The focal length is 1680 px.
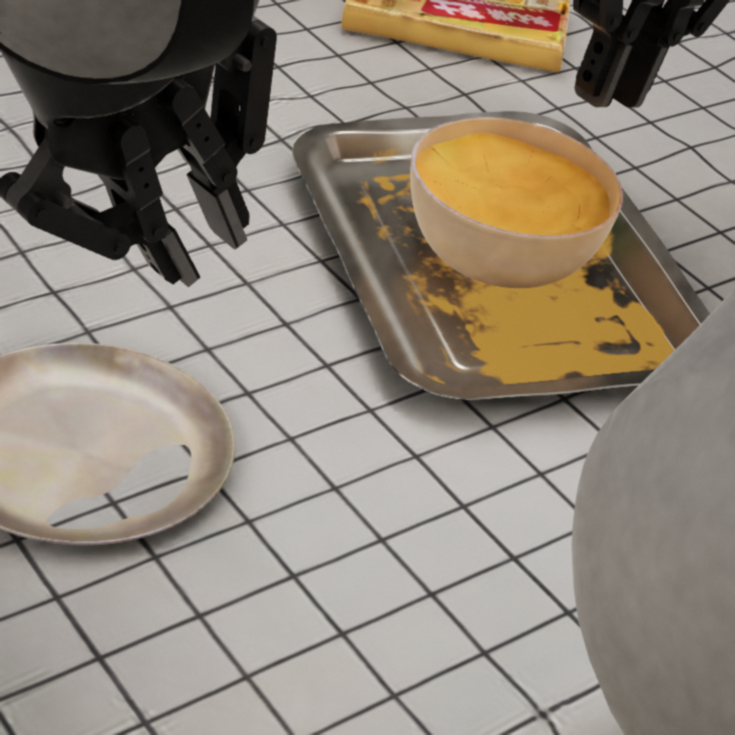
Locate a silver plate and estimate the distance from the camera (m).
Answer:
[88, 405], 0.805 m

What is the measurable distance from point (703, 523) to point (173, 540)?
50.9 cm

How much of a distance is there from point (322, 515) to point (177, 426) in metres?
0.088

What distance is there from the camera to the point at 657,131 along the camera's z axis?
1082 mm

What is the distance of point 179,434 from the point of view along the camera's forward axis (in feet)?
2.614

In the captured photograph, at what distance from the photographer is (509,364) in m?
0.867

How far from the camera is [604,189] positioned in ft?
3.041

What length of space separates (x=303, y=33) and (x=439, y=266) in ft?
0.893

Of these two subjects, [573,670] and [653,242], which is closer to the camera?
[573,670]

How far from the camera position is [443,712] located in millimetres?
683

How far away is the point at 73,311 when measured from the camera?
858mm

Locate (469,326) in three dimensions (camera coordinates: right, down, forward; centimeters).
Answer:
(5.4, -2.1, 88.8)

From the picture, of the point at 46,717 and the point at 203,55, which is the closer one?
the point at 203,55

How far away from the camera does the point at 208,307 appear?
87.6cm

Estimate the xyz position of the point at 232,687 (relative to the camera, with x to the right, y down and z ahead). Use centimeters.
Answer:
(-5.5, 13.0, 68.2)

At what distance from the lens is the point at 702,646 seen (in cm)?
25.4

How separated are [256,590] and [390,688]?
7.6 centimetres

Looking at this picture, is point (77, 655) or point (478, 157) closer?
point (77, 655)
